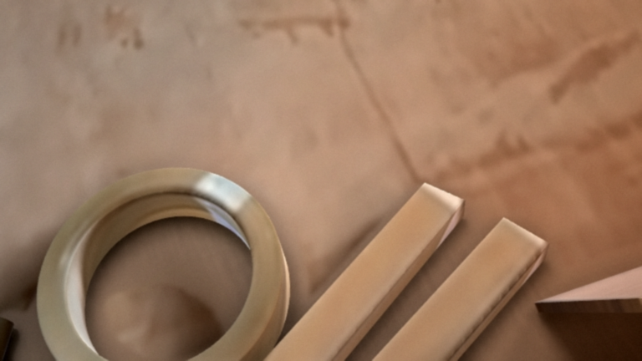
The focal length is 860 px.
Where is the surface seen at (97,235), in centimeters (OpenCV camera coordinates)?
(-9.7, 2.4, 37.5)

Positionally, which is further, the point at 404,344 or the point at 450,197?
the point at 450,197

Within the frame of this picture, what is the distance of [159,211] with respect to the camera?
0.39 metres

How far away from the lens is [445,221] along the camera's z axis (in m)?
0.36

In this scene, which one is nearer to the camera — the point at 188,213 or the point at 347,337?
the point at 347,337

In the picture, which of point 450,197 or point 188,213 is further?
point 188,213

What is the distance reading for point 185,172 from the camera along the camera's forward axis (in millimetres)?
378

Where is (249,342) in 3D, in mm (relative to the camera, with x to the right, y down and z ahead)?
(-28, 63, 336)

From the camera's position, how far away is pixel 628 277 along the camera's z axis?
31.5cm

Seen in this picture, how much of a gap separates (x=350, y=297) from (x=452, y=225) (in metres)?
0.06

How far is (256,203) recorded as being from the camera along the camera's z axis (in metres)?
0.37

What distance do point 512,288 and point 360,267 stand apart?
0.203ft

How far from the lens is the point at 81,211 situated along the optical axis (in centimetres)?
37.4

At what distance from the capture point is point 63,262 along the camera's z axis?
1.189 ft

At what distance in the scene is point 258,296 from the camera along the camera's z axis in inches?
13.60

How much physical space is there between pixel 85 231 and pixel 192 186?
0.05 metres

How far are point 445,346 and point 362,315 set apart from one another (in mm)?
35
